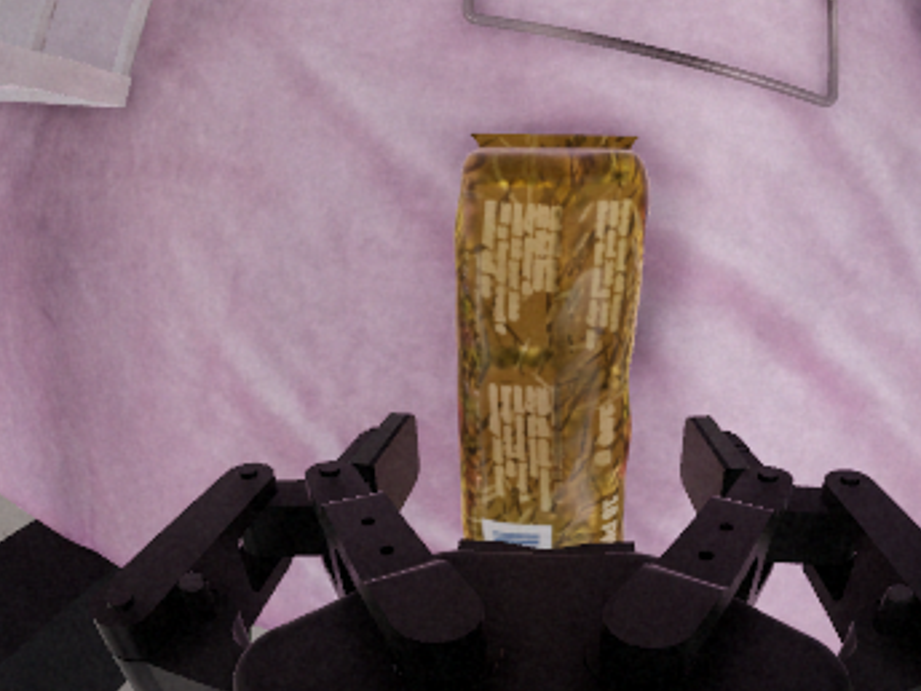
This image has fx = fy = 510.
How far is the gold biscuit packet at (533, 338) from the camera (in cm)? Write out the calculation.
Real size: about 4.9 cm
Edge pixels: (455, 332), (631, 346)
Apparent size = sqrt((631 - 455)^2 + (346 - 332)^2) = 177 px
Distance from the camera = focal length * real size / apparent size = 510 * 4.9 / 177 = 14.1 cm
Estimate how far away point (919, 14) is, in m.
0.164
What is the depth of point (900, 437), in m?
0.184
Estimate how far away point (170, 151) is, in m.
0.184
